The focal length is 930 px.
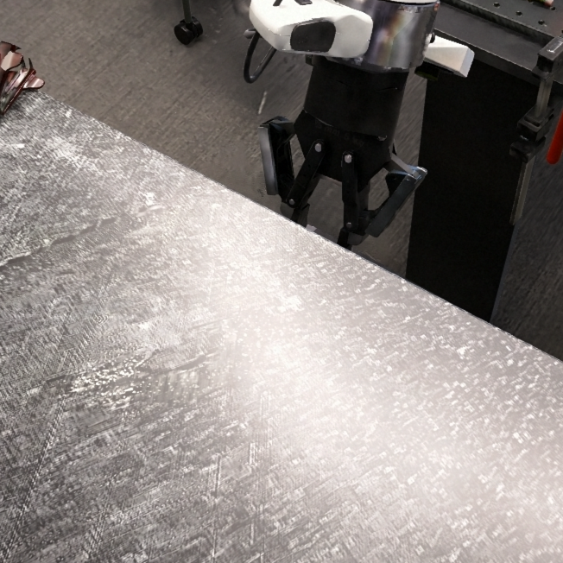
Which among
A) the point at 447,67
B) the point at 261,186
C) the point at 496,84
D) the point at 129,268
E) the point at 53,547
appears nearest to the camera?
the point at 53,547

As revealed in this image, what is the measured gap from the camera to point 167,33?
83.53 inches

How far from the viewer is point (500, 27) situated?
3.156 ft

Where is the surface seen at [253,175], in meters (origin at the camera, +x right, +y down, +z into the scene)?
(-0.056, -0.212, 1.866)

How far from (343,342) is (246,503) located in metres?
0.130

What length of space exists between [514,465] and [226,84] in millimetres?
1563

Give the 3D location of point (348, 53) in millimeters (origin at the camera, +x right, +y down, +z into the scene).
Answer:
(47, -160, 654)

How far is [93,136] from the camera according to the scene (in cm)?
75.0

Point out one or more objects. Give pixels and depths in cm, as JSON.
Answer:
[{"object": "dark red staple remover", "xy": [8, 59], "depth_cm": 74.7}]

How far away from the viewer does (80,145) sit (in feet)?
2.442

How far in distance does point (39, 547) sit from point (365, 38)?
1.303 feet

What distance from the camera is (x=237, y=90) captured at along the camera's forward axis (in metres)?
2.008

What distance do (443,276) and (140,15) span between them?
1123 millimetres

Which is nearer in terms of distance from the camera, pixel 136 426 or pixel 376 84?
pixel 136 426

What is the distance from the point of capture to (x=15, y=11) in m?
2.183

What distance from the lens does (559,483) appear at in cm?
57.0

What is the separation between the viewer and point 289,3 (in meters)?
0.656

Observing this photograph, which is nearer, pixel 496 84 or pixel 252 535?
pixel 252 535
